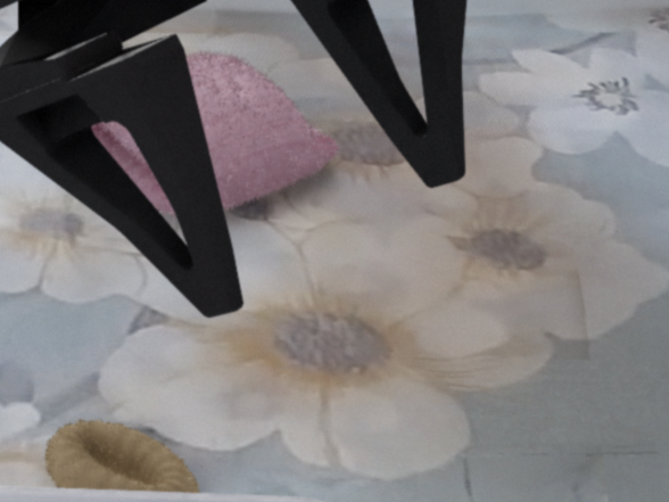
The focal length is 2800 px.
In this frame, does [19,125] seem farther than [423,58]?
No

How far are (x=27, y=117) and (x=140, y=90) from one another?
48 mm

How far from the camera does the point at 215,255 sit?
717 mm

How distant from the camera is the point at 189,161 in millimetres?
703

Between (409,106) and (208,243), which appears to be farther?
(409,106)

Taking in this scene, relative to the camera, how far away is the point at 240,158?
2.929ft

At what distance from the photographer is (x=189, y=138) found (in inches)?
27.64

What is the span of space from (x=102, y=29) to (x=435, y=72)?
3.78 inches

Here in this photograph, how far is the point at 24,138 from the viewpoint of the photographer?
2.385 ft

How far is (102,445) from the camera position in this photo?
0.791 metres

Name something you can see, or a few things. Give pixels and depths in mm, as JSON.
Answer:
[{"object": "pink fuzzy cloth", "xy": [263, 155], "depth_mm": 896}]

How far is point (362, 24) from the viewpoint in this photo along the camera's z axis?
2.630 ft

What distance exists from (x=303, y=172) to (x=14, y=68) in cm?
20.8

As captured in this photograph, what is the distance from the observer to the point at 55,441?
0.790 m

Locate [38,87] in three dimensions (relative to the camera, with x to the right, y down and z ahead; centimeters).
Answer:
(-7.5, -4.2, 71.0)

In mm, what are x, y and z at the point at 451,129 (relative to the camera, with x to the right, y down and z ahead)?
(32, -34, 779)

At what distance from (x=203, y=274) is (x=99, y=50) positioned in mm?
65

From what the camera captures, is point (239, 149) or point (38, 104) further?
point (239, 149)
